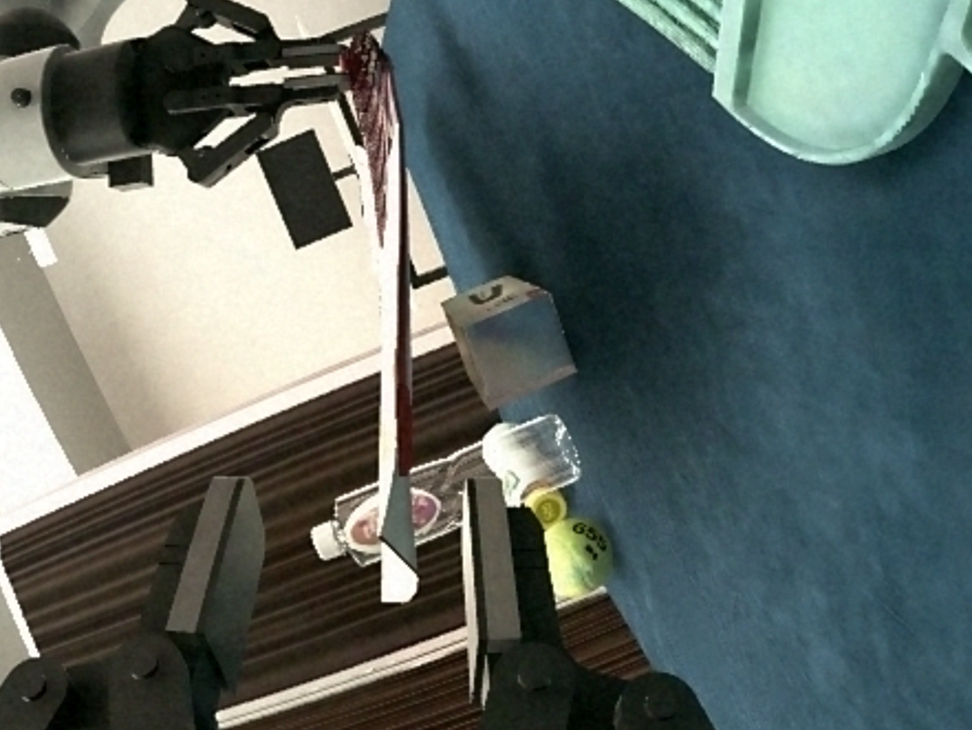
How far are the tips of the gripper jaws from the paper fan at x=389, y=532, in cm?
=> around 8.1 cm
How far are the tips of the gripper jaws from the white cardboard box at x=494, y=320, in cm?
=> around 31.1 cm
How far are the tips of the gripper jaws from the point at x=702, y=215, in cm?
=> around 13.4 cm
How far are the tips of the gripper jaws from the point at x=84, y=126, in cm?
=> around 34.3 cm
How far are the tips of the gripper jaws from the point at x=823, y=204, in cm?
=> around 11.8 cm
